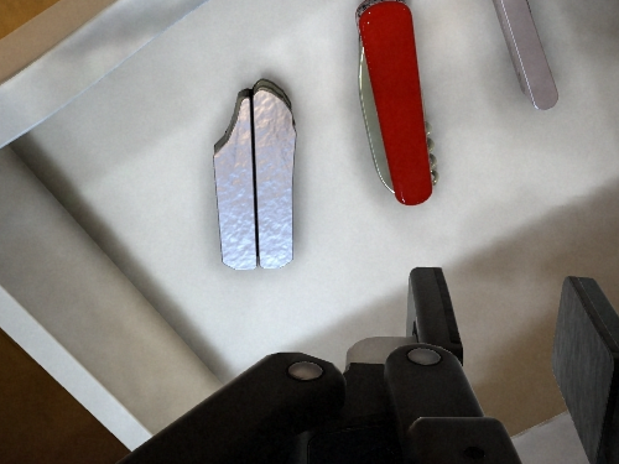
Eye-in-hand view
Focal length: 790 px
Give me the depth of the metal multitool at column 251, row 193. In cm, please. 33.9 centimeters
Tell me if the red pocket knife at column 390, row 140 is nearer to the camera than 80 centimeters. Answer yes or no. yes
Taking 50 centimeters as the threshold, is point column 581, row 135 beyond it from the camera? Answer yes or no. no
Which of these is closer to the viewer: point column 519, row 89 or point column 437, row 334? point column 437, row 334
